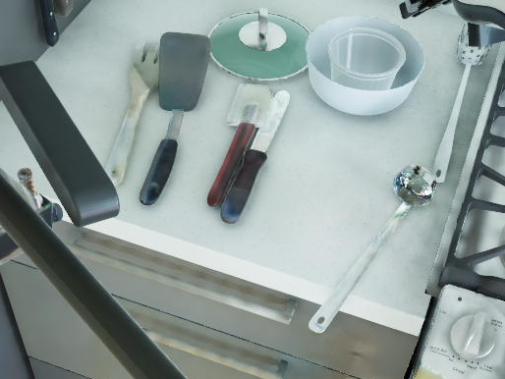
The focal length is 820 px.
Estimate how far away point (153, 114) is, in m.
1.199
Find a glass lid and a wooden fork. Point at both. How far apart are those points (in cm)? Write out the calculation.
Glass lid: pixel (245, 34), depth ≈ 128.1 cm
Wooden fork: pixel (114, 169), depth ≈ 111.3 cm
Gap across the image ≈ 29.0 cm
Depth gap = 128.1 − 111.3 = 16.8 cm
Total distance = √(gap across the image² + depth gap²) = √(29.0² + 16.8²) = 33.5 cm
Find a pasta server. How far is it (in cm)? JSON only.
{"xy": [444, 158], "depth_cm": 116.5}
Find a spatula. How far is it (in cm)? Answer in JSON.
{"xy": [177, 80], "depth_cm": 120.8}
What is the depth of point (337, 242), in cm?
107.0
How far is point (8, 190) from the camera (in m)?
0.598
